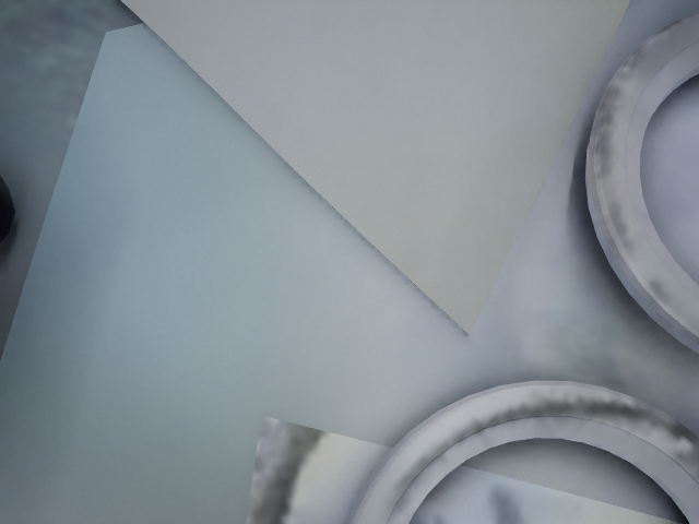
camera depth of the ring seen at <659, 274> = 0.157 metres
distance camera to the surface at <472, 369> = 0.176 metres
the surface at <608, 27> camera depth = 0.187 metres
